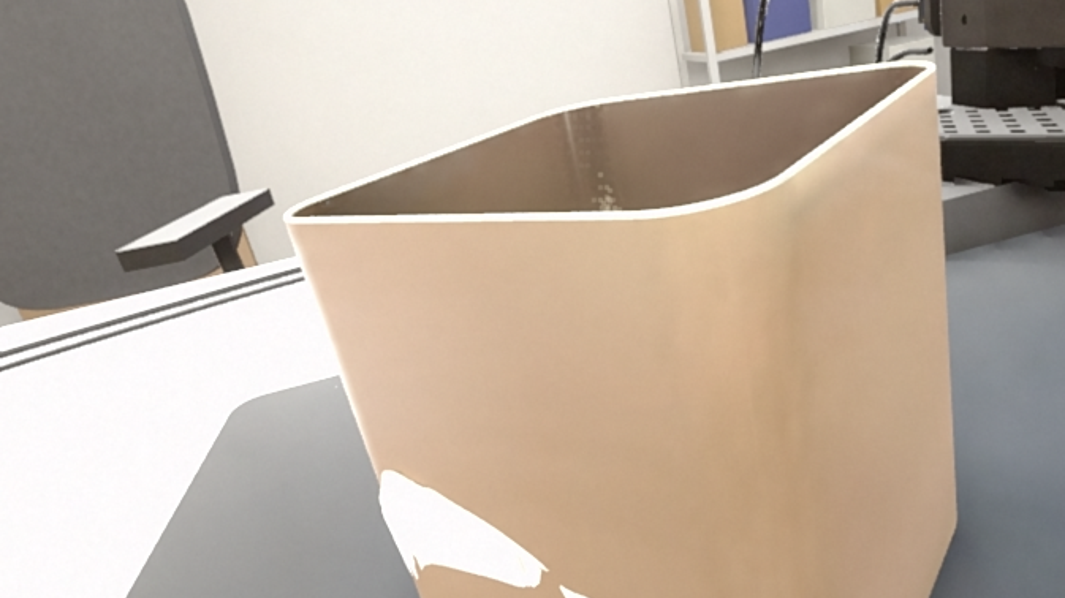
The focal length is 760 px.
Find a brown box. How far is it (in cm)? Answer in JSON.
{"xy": [583, 329], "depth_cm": 7.7}
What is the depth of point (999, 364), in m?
0.184
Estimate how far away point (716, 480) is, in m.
0.075
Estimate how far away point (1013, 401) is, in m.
0.169
